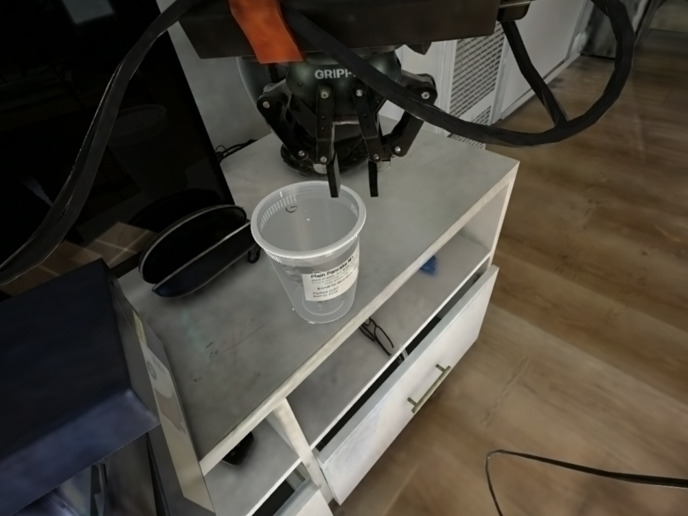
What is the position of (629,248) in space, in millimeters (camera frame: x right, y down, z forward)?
(969, -34, 1287)

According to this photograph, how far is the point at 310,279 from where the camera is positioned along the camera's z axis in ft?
1.244

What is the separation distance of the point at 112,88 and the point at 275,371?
1.059 ft

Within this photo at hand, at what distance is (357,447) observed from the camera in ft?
2.119

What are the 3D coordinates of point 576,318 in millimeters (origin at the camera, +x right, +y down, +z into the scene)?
(688, 178, 1121)

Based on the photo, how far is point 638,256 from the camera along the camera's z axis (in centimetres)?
125.9

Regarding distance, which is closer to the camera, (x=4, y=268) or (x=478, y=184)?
(x=4, y=268)

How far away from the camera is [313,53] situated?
0.238 meters

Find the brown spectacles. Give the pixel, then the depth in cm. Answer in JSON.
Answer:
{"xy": [388, 347], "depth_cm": 63.9}

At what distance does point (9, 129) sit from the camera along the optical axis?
35.4cm

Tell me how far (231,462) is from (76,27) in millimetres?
547

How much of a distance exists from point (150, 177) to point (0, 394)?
11.77 inches

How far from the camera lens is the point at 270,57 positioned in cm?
18.1

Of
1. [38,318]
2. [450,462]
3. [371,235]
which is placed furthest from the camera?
[450,462]

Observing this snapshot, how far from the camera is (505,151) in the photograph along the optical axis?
1.752 meters

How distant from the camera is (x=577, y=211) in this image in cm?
143.3

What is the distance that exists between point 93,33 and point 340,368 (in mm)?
543

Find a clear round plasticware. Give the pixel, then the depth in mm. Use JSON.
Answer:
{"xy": [325, 217], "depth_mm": 388}

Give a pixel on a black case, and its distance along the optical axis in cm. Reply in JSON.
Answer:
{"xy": [167, 262], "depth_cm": 52.0}

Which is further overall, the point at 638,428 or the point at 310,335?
the point at 638,428
